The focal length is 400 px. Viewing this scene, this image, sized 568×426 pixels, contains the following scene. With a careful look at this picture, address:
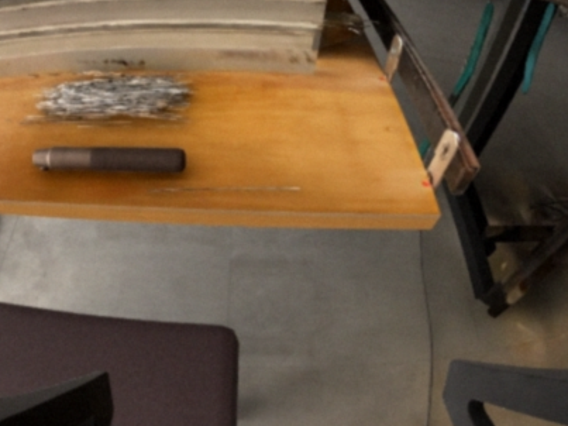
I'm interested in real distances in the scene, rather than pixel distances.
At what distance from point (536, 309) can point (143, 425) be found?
1058 millimetres

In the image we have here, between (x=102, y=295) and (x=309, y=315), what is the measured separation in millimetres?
481

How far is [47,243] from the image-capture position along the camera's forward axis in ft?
2.95

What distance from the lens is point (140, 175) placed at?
0.682 feet

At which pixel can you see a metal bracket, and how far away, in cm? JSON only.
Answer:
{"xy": [436, 168], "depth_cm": 22.1}

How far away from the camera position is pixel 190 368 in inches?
12.85

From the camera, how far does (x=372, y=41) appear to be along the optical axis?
1.60m

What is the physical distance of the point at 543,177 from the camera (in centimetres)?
124.6

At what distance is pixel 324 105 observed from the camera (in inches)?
10.13

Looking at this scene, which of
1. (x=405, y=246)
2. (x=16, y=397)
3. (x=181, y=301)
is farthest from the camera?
(x=405, y=246)

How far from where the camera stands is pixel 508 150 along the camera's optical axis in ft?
4.26

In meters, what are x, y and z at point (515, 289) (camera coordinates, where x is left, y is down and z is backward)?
(-0.548, 0.185, -0.828)

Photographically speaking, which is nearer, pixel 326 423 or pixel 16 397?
pixel 16 397

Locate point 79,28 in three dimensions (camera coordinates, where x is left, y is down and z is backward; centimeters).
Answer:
(15.1, -13.8, -24.9)

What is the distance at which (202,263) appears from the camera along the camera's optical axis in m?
0.93

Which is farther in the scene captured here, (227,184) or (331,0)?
(331,0)

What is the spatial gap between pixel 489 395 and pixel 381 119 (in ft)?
0.66

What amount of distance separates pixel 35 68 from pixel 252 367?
2.372 feet
